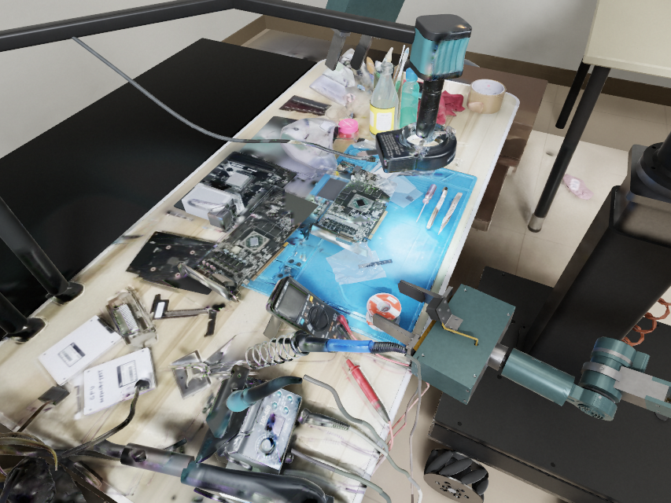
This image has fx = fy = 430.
[request] The brown tape roll near (479, 102) or the spot at (529, 126), which one's closer?
[reply] The brown tape roll near (479, 102).
[request] Determine whether the red test probe near (366, 389) or the pink wrapper near (576, 189) is closer to the camera.
[reply] The red test probe.
[request] Seen from the camera, which is farther off, the grey soldering station near (234, 443) or the teal black instrument near (398, 155)?
[reply] The teal black instrument.
[request] What's the straight distance from the pink wrapper near (576, 189) over to the red test probe near (366, 389)?
[reply] 1780 mm.
